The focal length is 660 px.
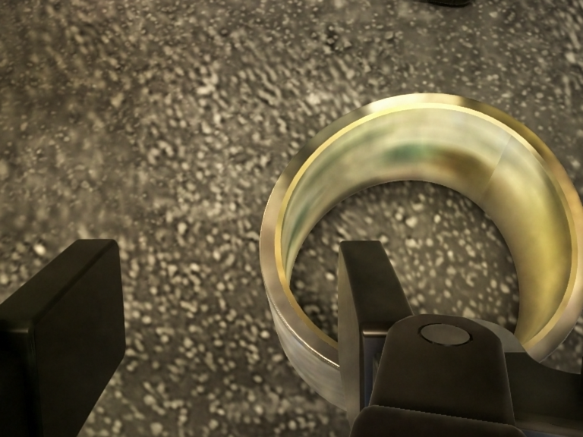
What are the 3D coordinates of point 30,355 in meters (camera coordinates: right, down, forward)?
(-0.030, 0.016, 0.075)

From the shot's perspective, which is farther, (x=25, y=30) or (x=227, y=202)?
(x=25, y=30)

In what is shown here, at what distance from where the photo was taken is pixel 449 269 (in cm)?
21.5

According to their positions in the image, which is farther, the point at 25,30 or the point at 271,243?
the point at 25,30

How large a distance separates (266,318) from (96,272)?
0.381 feet

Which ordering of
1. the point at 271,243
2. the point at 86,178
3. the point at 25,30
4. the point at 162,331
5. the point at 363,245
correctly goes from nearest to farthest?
the point at 363,245 < the point at 271,243 < the point at 162,331 < the point at 86,178 < the point at 25,30

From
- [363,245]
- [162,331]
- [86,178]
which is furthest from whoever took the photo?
[86,178]

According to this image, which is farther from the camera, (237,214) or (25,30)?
(25,30)

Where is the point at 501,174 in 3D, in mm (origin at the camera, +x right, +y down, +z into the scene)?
(63, -13, 196)

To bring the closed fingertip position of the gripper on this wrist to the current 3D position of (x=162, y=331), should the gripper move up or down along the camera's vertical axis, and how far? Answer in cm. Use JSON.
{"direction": "down", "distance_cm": 2.3}

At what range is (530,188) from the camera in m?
0.186

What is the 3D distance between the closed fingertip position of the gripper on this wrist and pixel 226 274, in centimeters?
10.2

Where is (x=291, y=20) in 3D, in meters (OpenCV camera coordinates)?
(0.000, -0.077, 0.256)

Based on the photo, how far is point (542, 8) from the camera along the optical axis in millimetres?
257

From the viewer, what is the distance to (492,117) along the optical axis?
0.180 metres

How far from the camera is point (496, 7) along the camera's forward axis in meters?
0.257

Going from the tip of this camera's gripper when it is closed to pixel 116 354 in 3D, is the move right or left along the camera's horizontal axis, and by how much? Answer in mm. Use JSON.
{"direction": "left", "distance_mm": 18}

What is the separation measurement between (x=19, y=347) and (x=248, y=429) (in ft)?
0.432

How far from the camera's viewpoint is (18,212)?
0.225 metres

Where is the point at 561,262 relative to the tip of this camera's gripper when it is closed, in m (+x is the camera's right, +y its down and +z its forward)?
(0.081, -0.001, 0.058)

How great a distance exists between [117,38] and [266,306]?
122 millimetres

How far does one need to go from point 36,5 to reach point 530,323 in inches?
8.53

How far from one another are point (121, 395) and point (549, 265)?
0.131 meters

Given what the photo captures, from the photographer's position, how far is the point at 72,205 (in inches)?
8.89

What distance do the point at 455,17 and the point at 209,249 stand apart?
13.2 centimetres

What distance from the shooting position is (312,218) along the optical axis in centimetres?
21.1

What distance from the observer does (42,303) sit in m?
0.080
